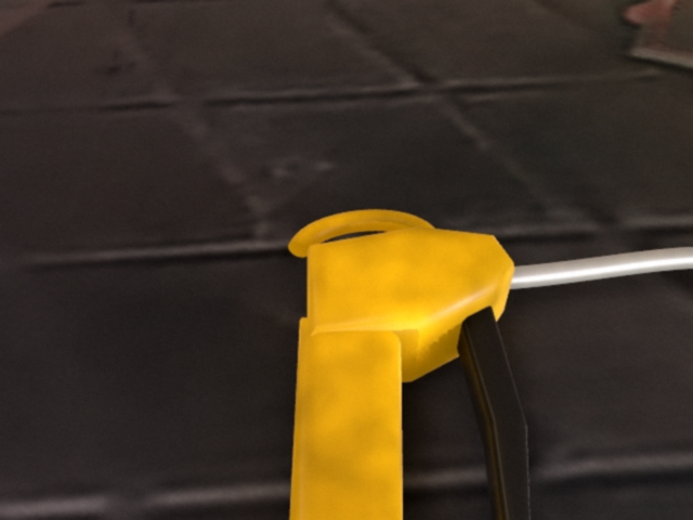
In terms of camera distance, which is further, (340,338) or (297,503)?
(340,338)

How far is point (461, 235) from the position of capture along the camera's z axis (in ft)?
0.720

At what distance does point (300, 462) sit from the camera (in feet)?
0.576

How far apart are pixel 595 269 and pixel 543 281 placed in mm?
17

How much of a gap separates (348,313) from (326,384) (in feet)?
0.070

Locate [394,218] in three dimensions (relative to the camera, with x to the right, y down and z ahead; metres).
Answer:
(0.016, -0.013, 0.242)

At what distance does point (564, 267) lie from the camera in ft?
0.748

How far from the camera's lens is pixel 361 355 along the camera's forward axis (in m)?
0.194

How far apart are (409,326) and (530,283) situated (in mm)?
48

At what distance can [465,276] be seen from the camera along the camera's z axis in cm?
20.9

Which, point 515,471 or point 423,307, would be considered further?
point 423,307

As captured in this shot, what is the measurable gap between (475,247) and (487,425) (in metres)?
0.052

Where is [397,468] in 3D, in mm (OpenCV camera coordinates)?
(12, 49, 176)

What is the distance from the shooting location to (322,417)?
0.182 m

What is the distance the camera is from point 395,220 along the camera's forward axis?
242mm

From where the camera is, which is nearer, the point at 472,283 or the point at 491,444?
the point at 491,444

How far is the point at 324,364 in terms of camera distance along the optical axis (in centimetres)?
19.2
